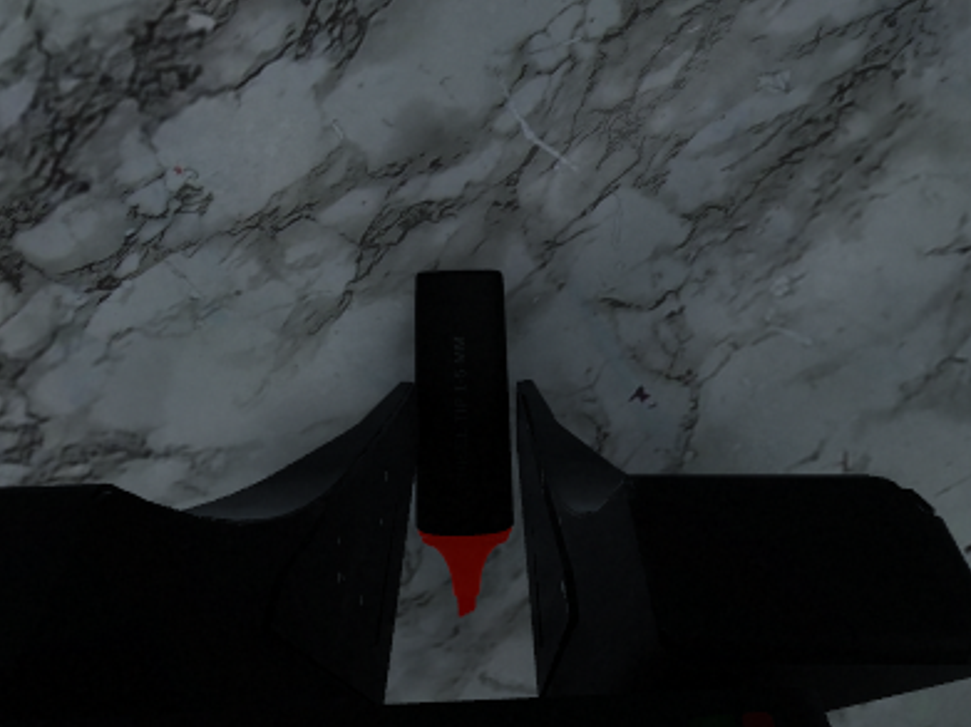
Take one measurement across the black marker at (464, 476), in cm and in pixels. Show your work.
Physical size ≈ 9.5 cm
Opposite edges: (464, 270), (464, 615)
Size in pixels = 615 - 270 = 345 px
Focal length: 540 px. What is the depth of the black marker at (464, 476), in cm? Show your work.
Distance from the camera = focal length × physical size / size in pixels = 540 × 9.5 / 345 = 14.9 cm
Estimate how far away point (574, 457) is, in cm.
9.0
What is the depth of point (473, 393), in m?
0.142
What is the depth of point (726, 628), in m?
0.029
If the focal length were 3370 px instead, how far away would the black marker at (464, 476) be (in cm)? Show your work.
Distance from the camera = focal length × physical size / size in pixels = 3370 × 9.5 / 345 = 92.8 cm
